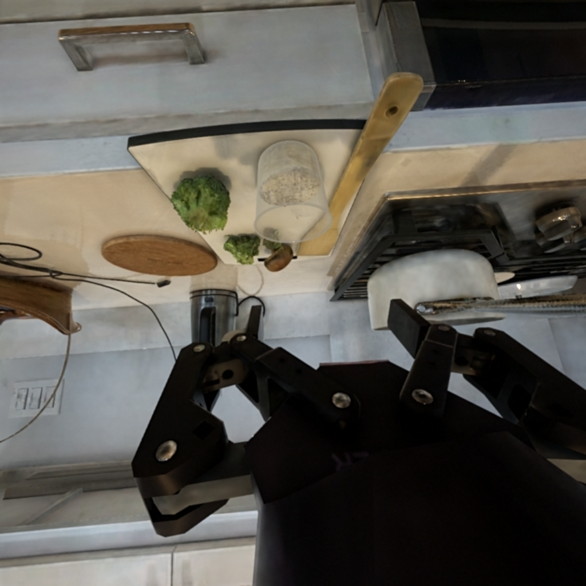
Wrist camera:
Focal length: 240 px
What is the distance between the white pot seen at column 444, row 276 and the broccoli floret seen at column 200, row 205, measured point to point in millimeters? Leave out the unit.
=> 325
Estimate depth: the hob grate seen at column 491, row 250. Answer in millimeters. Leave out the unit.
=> 392
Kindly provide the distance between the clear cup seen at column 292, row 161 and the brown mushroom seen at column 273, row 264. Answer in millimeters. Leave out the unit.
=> 204
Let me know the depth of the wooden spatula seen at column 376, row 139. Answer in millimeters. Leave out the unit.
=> 195
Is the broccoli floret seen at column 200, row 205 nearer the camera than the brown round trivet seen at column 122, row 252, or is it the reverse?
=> broccoli floret
